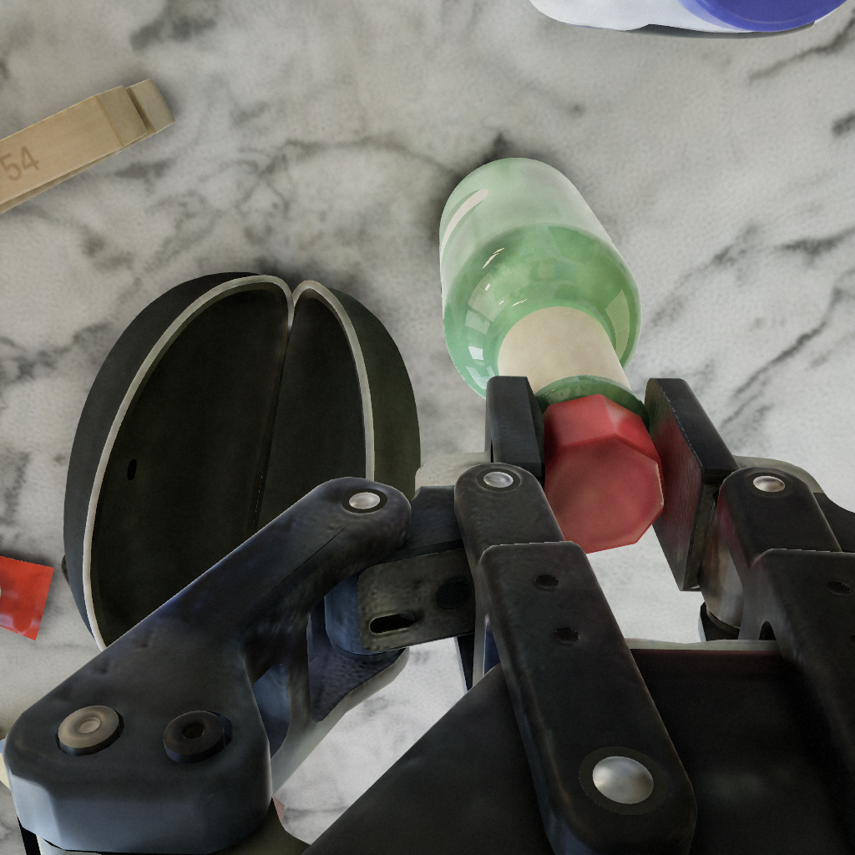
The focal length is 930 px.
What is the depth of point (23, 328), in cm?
33.0
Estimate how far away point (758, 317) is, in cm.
32.6
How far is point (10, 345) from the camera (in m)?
0.33
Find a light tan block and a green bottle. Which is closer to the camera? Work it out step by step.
Light tan block: at (31, 169), depth ≈ 25.7 cm
Green bottle: at (495, 232), depth ≈ 22.5 cm
Comparison: 22.5 < 25.7
Closer: green bottle
